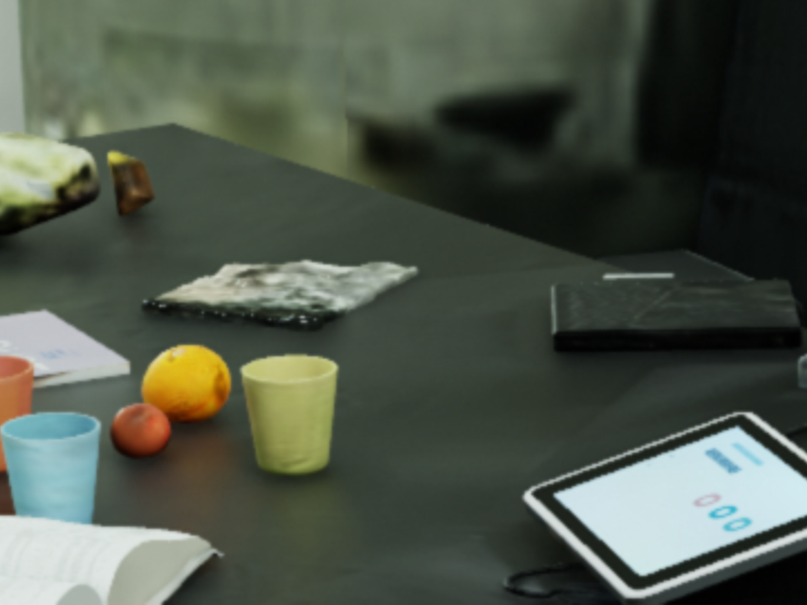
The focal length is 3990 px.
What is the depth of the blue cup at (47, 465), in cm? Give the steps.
Actual span: about 6.9 cm
Edges: (7, 462), (95, 470)
Span in the image = sqrt((95 - 7)^2 + (470 - 462)^2) = 88 px
Distance from the camera = focal length * actual span / span in the image = 3990 * 6.9 / 88 = 312.9 cm
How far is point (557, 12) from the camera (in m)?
4.889
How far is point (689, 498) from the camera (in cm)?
292.6
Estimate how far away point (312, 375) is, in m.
3.248
